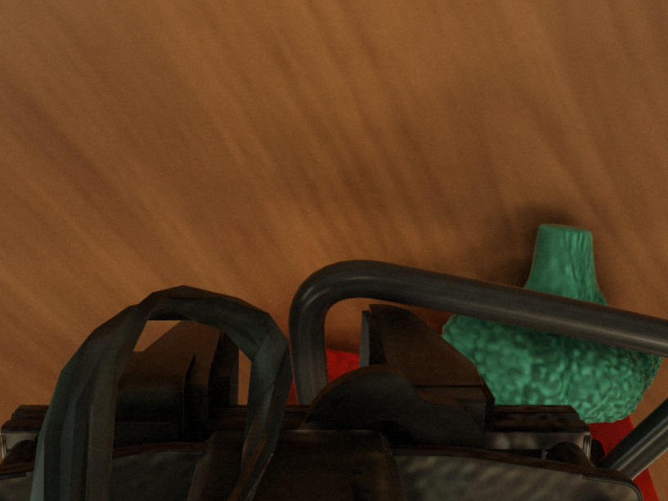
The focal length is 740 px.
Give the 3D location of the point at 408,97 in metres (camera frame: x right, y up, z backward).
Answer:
(0.018, 0.037, -0.181)

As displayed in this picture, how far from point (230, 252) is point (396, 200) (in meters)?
0.050

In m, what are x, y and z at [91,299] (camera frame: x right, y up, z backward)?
(-0.075, -0.015, -0.225)

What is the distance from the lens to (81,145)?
19.3cm

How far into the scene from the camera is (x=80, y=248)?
0.700 feet

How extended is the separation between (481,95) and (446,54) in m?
0.014

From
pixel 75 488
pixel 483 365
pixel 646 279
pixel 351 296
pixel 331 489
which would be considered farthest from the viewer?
pixel 646 279

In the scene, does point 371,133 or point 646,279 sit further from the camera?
point 646,279

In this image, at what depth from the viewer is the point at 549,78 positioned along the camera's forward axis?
0.177 metres

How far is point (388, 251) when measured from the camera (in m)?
0.209

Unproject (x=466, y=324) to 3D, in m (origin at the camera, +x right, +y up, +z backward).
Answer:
(0.034, -0.019, -0.192)

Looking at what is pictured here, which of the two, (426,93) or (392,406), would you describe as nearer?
(392,406)

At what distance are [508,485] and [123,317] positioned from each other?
68 mm

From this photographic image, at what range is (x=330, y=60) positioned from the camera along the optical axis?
0.578ft

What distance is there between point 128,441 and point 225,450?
23 millimetres

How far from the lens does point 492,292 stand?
0.164 metres

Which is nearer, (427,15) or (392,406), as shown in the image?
(392,406)

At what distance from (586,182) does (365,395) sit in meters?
0.107

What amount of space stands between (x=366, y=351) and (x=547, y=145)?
0.243ft

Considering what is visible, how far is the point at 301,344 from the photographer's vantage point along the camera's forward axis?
170 millimetres

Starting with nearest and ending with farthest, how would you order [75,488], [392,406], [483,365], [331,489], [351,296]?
[75,488], [331,489], [392,406], [351,296], [483,365]

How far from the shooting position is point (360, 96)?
18.1 centimetres

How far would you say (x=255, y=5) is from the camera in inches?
6.65
